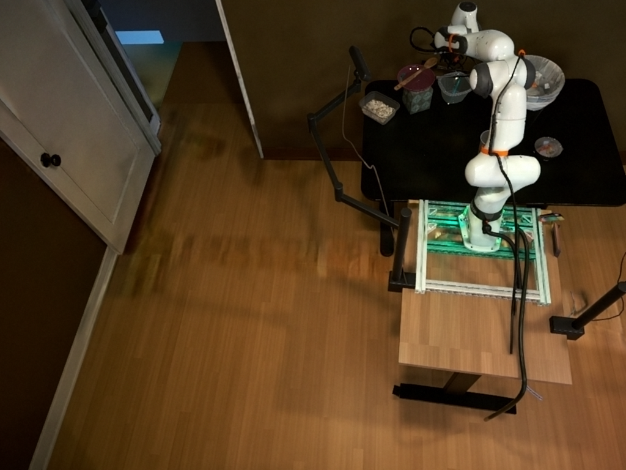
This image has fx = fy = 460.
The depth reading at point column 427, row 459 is 2.22 metres.
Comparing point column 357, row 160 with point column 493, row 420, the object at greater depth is point column 357, row 160.
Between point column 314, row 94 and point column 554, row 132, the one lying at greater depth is point column 314, row 94.
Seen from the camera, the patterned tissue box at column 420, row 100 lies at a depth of 2.35 metres.
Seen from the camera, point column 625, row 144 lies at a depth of 2.84 metres.
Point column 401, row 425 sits 2.31 metres from the camera.
